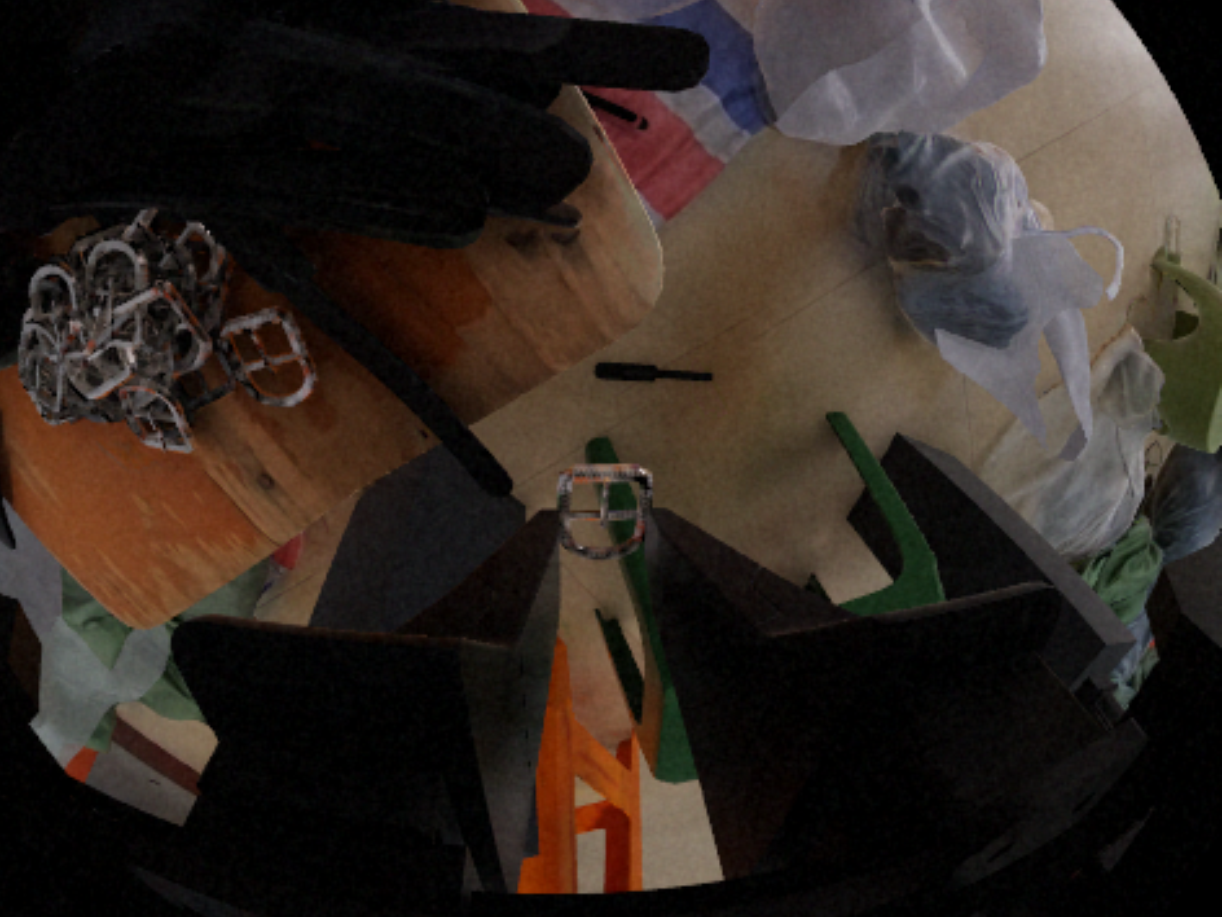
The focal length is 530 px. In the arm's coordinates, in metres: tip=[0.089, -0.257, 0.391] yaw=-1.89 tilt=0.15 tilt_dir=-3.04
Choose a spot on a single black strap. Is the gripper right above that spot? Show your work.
Single black strap: at (612, 369)
Going straight down, the gripper lands at: (540, 255)
Gap right in the picture ≈ 0.071 m
Gap up in the picture ≈ -0.119 m
Picture right, in the arm's axes = (cos(yaw), sin(yaw)) = (cos(-1.89), sin(-1.89)) = (-0.314, -0.949)
Picture up, in the arm's axes = (-sin(yaw), cos(yaw)) = (0.949, -0.314)
Move = gap right × picture right + gap up × picture up = 0.071 × (-0.314, -0.949) + (-0.119) × (0.949, -0.314) = (-0.135, -0.030) m
Goal = tip + move = (0.089, -0.257) + (-0.135, -0.030) = (-0.046, -0.287) m
Distance to move = √((-0.135)² + (-0.030)²) = 0.138 m
Lined up (within 0.02 m)? 0.138 ≥ 0.02, so no
